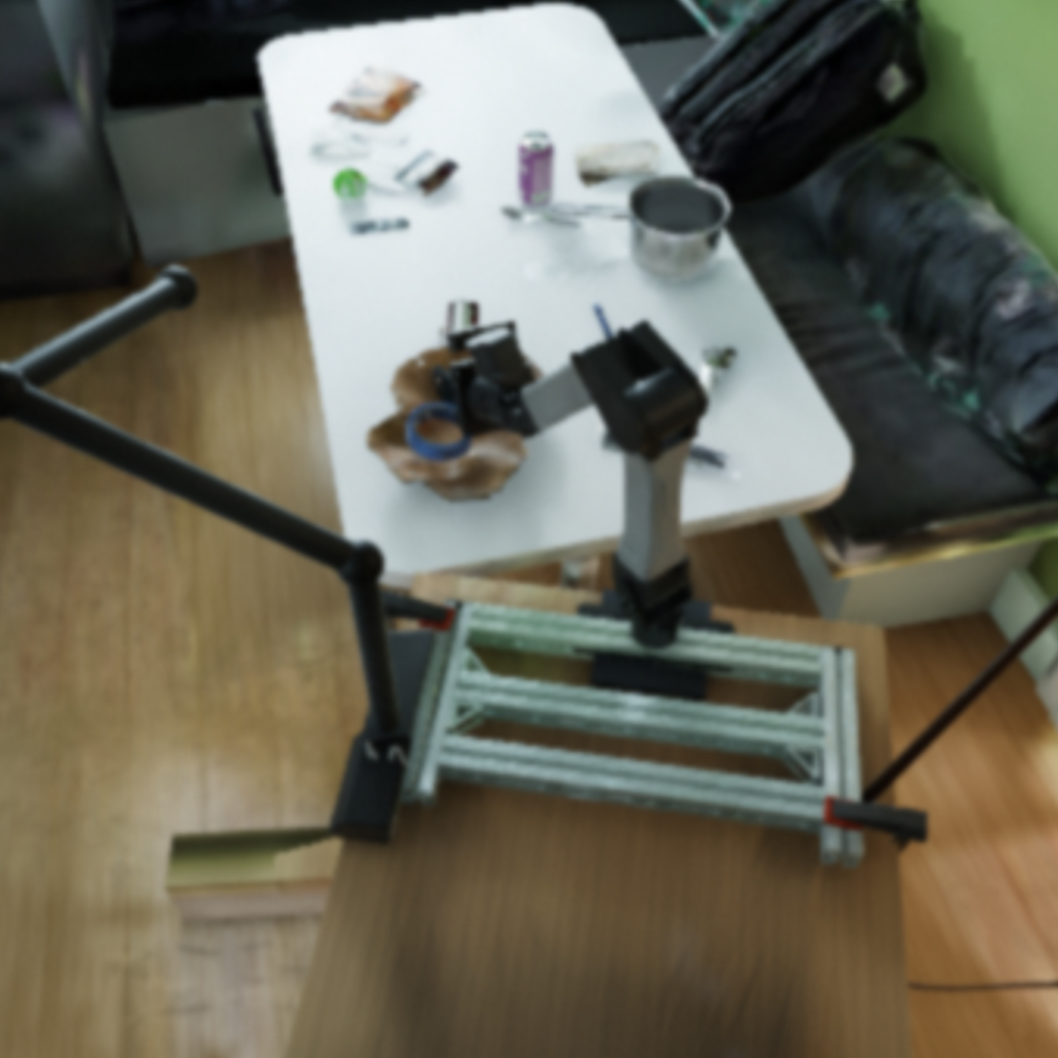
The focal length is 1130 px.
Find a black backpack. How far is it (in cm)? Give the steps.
Position in the image: (759, 110)
Opposite edges: (752, 12), (859, 146)
Apparent size = √((859 − 752)² + (146 − 12)²) = 171 px
Actual size ≈ 35.4 cm
Depth = focal length × actual size / apparent size = 1130 × 35.4 / 171 = 233.9 cm
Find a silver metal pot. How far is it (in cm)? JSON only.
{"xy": [675, 244], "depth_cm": 187.6}
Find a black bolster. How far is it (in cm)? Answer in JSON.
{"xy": [1034, 391], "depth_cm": 180.3}
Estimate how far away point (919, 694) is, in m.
2.220
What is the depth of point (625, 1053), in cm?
111.2
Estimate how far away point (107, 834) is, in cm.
204.7
